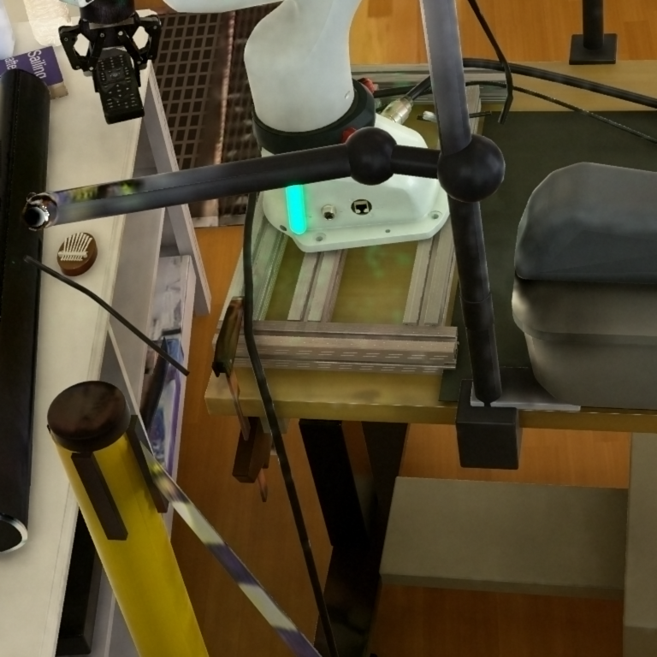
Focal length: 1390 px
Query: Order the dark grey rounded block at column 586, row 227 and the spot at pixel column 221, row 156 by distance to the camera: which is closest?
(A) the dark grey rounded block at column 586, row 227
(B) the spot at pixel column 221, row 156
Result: (A)
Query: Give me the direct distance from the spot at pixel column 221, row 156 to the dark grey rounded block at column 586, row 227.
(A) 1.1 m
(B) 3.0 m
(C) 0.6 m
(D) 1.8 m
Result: (D)
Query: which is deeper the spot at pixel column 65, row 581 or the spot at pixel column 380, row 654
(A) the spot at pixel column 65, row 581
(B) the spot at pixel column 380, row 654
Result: (B)
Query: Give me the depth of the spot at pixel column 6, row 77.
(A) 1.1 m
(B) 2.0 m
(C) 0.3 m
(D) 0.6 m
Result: (B)
